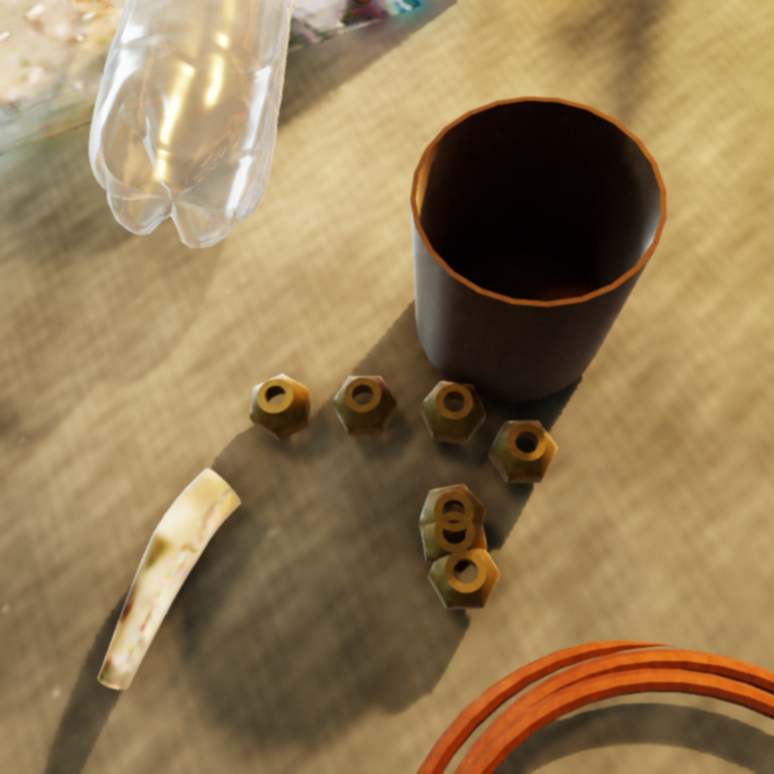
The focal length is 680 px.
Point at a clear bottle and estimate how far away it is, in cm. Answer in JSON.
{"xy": [200, 133], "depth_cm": 21.5}
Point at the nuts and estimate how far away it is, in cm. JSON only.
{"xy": [452, 540], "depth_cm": 20.7}
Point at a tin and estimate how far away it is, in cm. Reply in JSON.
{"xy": [516, 202], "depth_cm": 23.7}
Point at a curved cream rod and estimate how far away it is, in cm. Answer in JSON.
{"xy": [142, 621], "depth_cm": 20.3}
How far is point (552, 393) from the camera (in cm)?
23.5
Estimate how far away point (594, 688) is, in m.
0.197
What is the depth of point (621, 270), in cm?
21.6
